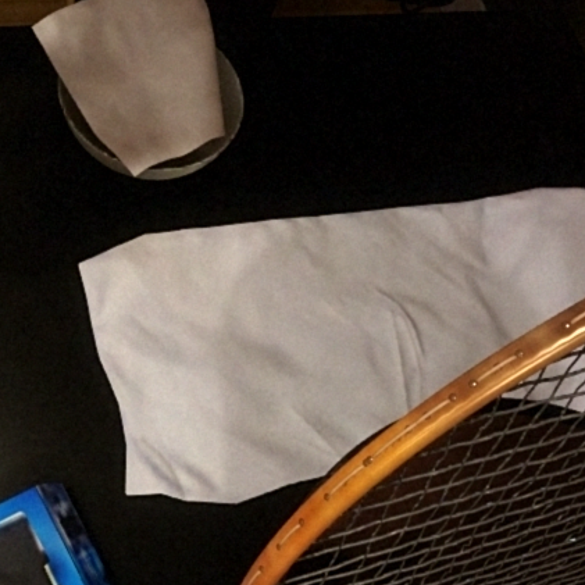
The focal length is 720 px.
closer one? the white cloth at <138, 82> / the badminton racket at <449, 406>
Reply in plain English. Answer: It looks like the badminton racket is nearer.
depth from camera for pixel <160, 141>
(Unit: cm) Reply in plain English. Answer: Looks like 60.5 centimeters.
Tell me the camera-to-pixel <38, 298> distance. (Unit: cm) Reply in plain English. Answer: Its depth is about 57.8 centimeters.
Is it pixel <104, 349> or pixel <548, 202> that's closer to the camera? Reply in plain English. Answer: The nearer one is pixel <104, 349>.
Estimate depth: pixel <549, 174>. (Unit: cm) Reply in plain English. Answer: I'd estimate 81.9 centimeters.
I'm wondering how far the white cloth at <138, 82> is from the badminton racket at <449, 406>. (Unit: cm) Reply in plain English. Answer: Around 53.2 centimeters, point to point.
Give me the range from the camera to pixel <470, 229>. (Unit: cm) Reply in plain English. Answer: About 74.7 centimeters from the camera.
